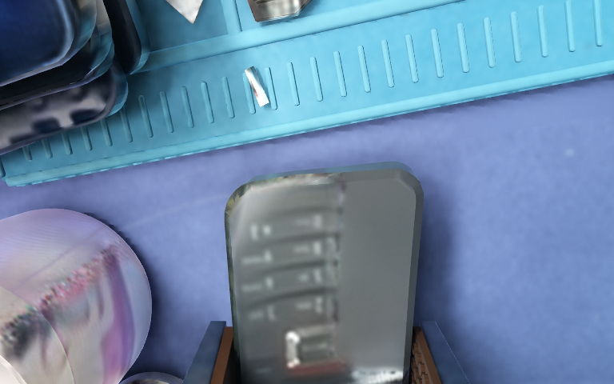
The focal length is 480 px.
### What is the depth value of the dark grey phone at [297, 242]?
around 12.0 cm

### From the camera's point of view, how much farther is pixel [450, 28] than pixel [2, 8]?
around 4.6 cm

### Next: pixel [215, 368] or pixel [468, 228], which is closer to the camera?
pixel [215, 368]

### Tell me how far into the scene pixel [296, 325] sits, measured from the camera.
around 12.3 cm

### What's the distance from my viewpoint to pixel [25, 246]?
around 13.0 cm

